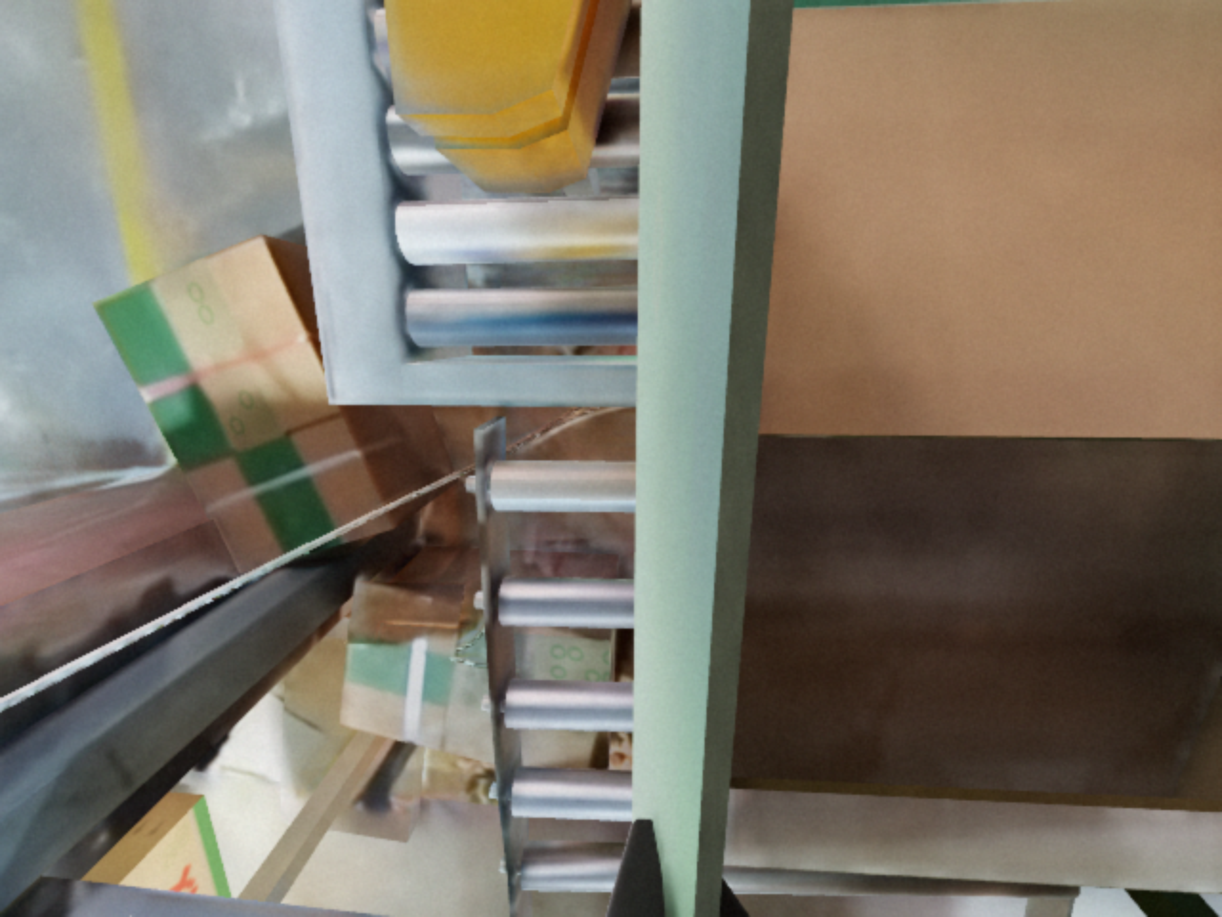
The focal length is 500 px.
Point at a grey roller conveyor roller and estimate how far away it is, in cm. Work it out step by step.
Position in the image: (512, 604)
Opposite edges: (565, 626), (567, 577)
Apparent size = sqrt((567 - 565)^2 + (626 - 577)^2) = 49 px
Actual size ≈ 2.6 cm
Distance = focal length * actual size / apparent size = 500 * 2.6 / 49 = 26.5 cm
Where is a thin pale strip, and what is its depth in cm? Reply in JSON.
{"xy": [239, 581], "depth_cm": 53.0}
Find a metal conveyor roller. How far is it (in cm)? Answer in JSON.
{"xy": [527, 234], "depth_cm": 22.8}
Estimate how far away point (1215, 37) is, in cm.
9.3
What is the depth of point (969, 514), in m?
0.147
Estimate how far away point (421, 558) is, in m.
1.018
